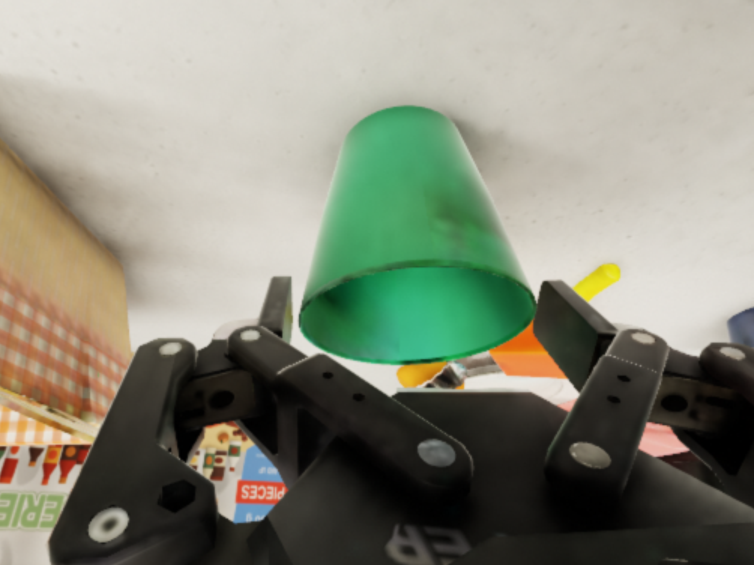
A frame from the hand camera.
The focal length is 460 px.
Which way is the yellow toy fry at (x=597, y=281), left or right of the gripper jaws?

right

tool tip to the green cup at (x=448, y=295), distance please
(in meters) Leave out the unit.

0.029

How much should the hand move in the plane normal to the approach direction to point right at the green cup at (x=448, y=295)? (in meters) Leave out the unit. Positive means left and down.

-0.020, 0.012

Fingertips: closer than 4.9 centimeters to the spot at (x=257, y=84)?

no

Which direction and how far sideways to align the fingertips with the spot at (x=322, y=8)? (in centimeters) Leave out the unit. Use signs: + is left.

3.1

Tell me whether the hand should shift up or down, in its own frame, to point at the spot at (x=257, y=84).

up

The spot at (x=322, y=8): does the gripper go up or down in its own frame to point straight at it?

up

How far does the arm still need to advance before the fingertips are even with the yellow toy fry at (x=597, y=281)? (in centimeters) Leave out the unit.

9.6

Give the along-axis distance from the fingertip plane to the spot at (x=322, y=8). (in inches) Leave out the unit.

0.4

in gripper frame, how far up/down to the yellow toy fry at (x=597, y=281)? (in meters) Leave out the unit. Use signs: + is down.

0.043

